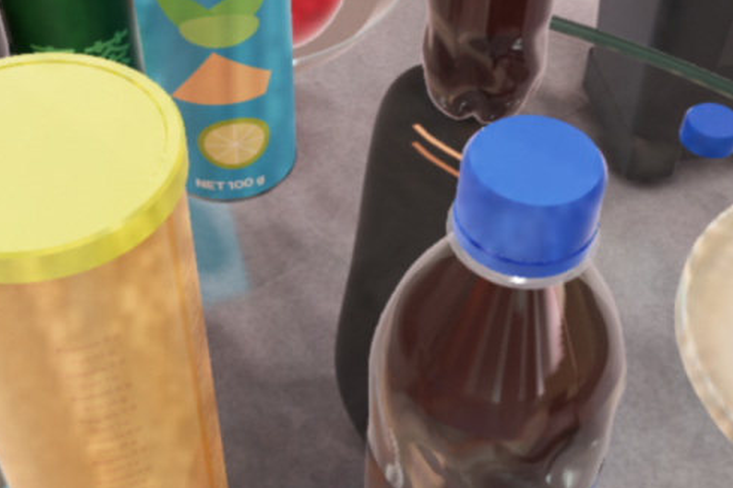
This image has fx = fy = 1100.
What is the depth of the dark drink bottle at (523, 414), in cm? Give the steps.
Actual size ≈ 6.0 cm
Endpoints: (368, 369), (610, 439)
Size in the image = √((610 - 368)² + (439 - 369)²) = 252 px
Distance from the camera = focal length · actual size / size in the image = 1100 · 6.0 / 252 = 26.2 cm
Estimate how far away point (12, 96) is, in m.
0.269
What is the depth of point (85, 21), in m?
0.476
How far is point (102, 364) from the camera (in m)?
0.270
